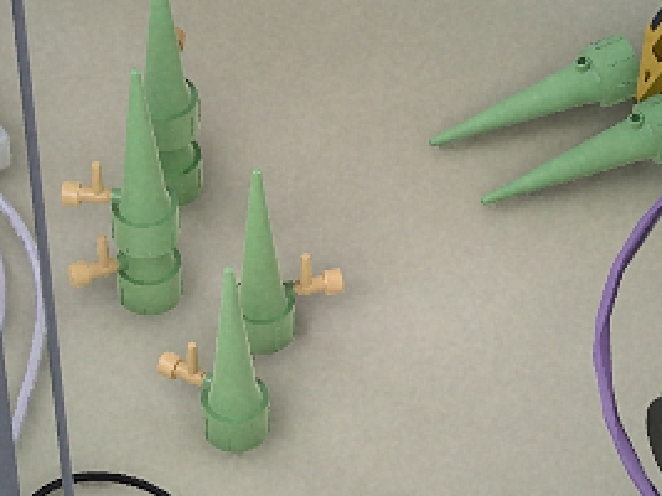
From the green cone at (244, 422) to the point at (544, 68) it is 0.9 ft.
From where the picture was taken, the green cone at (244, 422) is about 6.2 ft away.
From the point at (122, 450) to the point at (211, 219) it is 0.5 ft.
